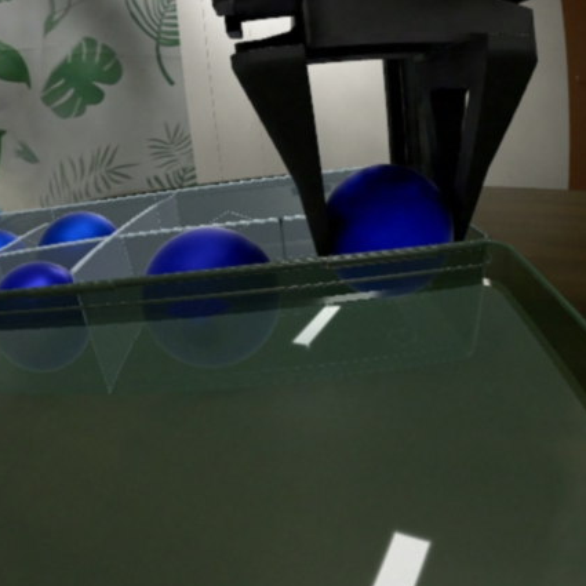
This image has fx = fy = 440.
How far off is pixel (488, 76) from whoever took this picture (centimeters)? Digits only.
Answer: 11.0
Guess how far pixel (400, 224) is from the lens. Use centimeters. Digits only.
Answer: 13.8
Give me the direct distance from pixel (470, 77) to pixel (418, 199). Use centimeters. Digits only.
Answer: 4.4
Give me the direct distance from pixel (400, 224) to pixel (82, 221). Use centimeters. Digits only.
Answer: 17.2
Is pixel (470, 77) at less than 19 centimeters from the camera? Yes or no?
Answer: Yes.
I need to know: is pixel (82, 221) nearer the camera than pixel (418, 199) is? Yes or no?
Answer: No.
